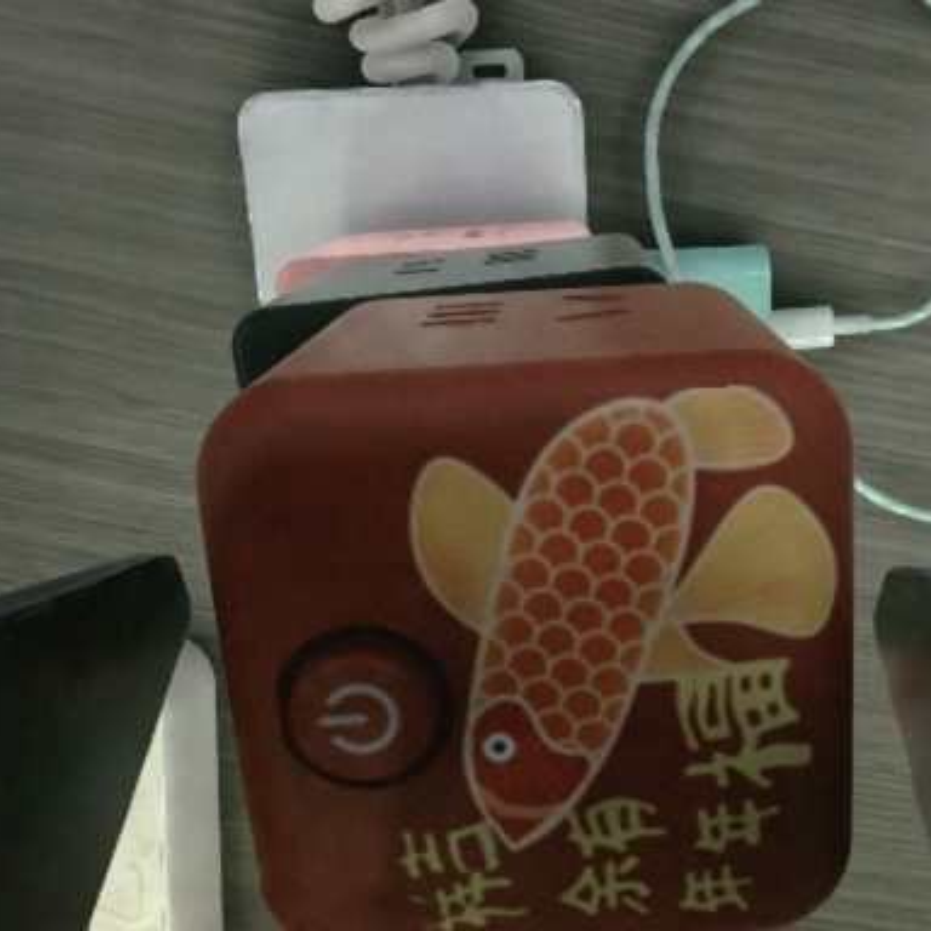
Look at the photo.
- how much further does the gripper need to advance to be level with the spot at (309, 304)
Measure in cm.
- 3.1 centimeters
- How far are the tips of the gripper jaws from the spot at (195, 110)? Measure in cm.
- 19.9 centimeters
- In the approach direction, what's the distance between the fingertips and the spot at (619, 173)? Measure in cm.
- 16.7 centimeters
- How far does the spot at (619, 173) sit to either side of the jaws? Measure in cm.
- Right by 1.2 centimeters
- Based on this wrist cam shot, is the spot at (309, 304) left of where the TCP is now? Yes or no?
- Yes
